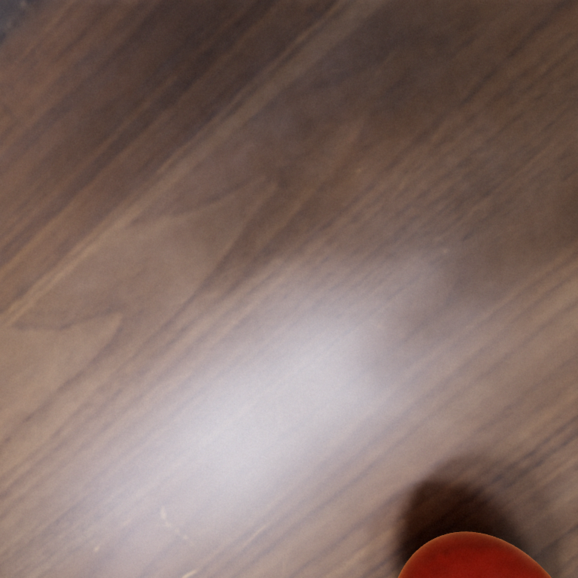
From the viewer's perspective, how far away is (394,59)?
0.544ft

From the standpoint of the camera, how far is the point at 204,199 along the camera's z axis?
174 millimetres

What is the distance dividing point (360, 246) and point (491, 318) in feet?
0.168

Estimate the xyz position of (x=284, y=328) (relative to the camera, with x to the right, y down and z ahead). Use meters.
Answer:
(-0.002, 0.014, 0.179)

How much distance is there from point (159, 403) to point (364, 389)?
74 mm

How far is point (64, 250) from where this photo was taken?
0.178 meters

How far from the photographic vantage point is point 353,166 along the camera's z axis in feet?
0.560

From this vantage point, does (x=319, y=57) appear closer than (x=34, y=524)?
Yes

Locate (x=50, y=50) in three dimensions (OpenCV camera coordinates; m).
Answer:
(-0.079, -0.079, 0.170)

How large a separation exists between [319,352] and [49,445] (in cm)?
10.5

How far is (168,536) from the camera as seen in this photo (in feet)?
0.626

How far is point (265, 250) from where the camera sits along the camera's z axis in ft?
0.576

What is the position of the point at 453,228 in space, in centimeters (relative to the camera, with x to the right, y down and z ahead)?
(5.5, -2.0, 17.2)

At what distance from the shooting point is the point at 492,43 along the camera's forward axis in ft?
0.538

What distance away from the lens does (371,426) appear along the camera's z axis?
0.598 feet

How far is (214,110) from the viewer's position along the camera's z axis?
0.170 metres

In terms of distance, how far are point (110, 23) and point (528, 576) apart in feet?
0.699

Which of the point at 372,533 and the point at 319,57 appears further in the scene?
the point at 372,533

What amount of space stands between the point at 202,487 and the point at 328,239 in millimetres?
101

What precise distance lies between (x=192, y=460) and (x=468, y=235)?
0.126 meters
